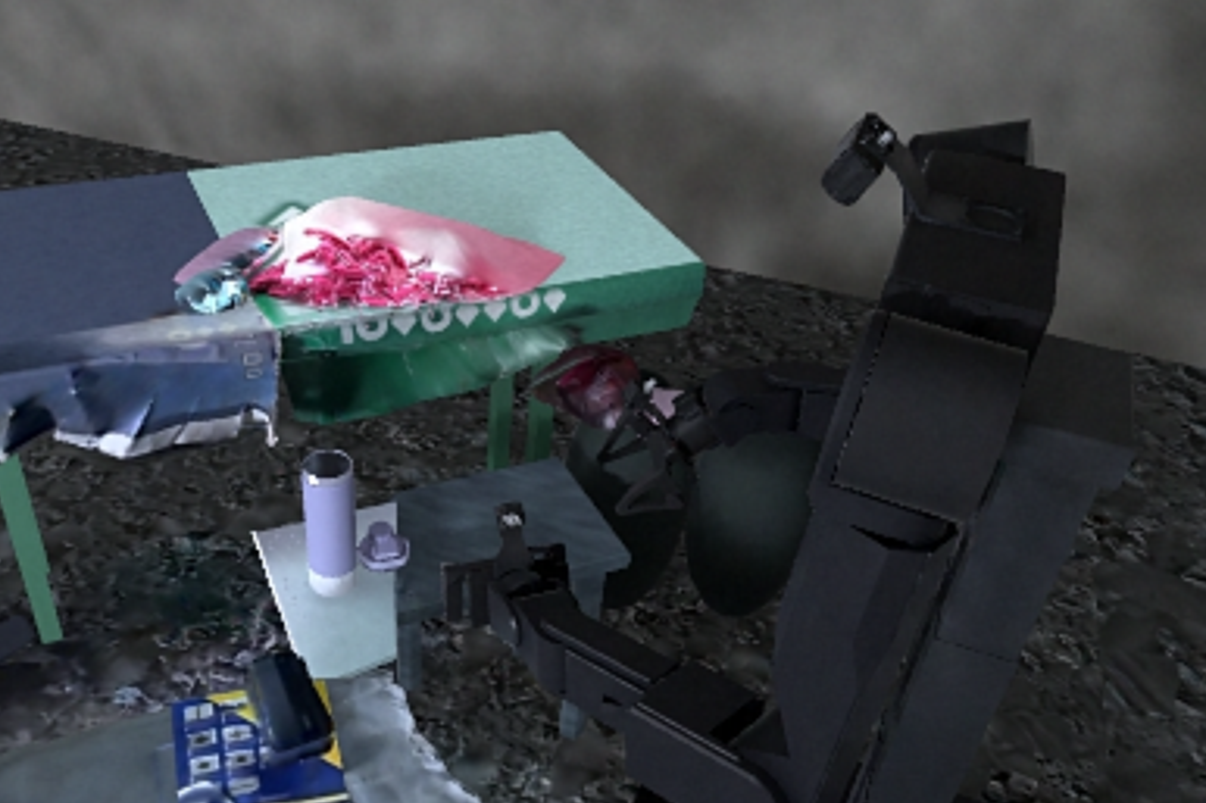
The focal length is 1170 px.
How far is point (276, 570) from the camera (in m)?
1.67
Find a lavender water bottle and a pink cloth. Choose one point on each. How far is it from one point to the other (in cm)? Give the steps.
Lavender water bottle: pixel (338, 504), depth ~ 152.7 cm
Pink cloth: pixel (254, 245), depth ~ 169.4 cm
Offset in the image plane ~ 40.8 cm
Depth offset = 169.4 - 152.7 = 16.7 cm
Straight-line distance = sqrt(offset in the image plane**2 + depth offset**2) = sqrt(40.8**2 + 16.7**2) = 44.1 cm
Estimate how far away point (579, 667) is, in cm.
110.5
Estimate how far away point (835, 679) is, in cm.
86.8
